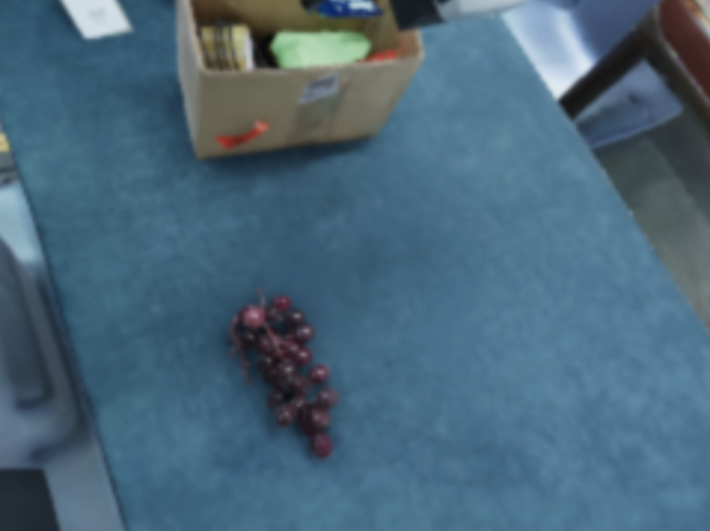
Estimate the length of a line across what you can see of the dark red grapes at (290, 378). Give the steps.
Real size ~ 15.2 cm
Edges: (259, 308), (326, 456)
Apparent size = sqrt((326 - 259)**2 + (456 - 308)**2) = 162 px
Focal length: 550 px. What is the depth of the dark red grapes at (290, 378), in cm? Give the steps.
Depth = focal length * real size / apparent size = 550 * 15.2 / 162 = 51.6 cm
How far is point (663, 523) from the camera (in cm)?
61.4
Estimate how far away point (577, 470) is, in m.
0.608
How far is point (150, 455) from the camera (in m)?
0.484
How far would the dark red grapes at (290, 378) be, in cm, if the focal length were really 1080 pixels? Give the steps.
Depth = focal length * real size / apparent size = 1080 * 15.2 / 162 = 101.3 cm
